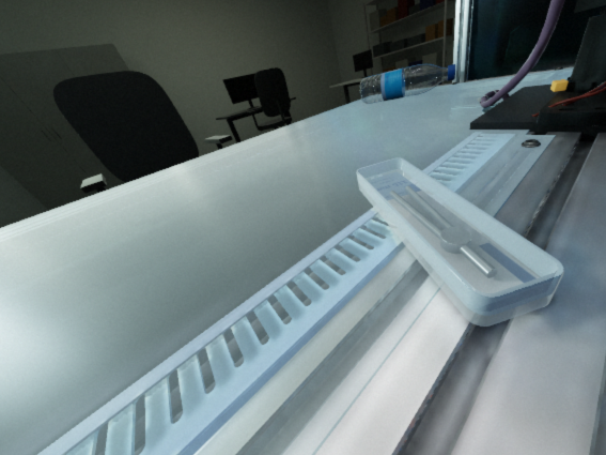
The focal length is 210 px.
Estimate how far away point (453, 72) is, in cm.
46.1
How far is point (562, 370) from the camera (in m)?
0.060
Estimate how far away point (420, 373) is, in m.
0.067
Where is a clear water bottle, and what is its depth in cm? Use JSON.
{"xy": [397, 79], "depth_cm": 49.5}
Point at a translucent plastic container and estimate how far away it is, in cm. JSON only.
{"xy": [463, 270], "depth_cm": 7.2}
